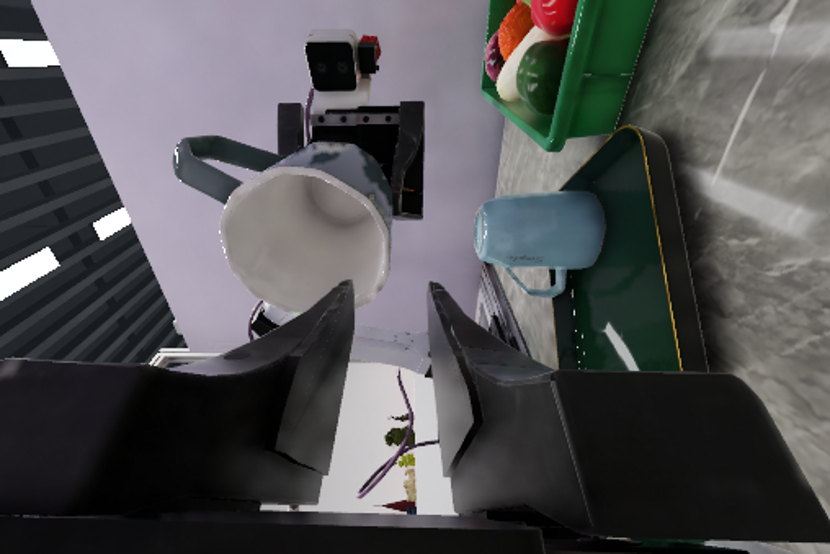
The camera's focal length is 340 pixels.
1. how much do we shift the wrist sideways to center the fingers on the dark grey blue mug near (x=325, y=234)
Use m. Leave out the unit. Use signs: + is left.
+0.06
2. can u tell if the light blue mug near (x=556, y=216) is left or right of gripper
right
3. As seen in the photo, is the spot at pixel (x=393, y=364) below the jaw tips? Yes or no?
Yes.
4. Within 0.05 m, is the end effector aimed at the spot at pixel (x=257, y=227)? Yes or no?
No.
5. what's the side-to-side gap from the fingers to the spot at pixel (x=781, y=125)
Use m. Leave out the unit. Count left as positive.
-0.20
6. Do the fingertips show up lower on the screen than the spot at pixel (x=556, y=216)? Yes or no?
Yes.
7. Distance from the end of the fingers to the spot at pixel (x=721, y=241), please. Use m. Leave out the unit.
0.21
